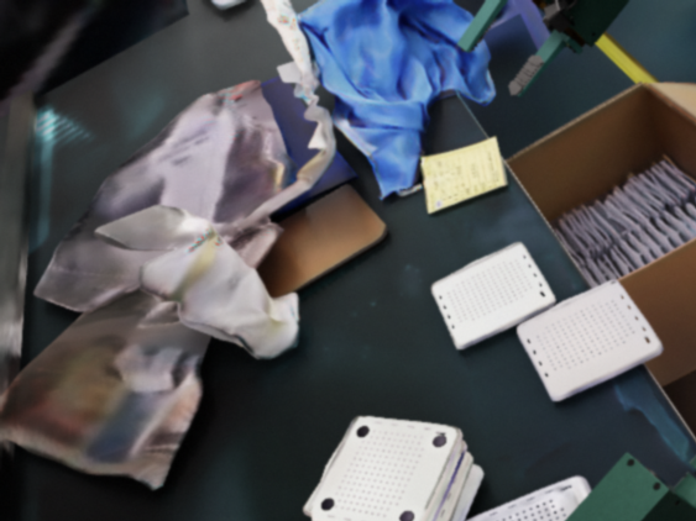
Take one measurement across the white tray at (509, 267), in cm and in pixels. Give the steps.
Real size ≈ 11.7 cm
Edges: (444, 318), (539, 270)
Size in pixels = sqrt((539 - 444)^2 + (318 - 270)^2) = 106 px
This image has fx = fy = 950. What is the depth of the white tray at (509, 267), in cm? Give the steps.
Depth = focal length * real size / size in pixels = 950 * 11.7 / 106 = 104.9 cm
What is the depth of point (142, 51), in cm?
194.9
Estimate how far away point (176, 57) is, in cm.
185.9
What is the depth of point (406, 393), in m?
1.020
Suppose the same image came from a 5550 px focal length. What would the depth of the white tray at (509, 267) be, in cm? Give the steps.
Depth = focal length * real size / size in pixels = 5550 * 11.7 / 106 = 612.6 cm
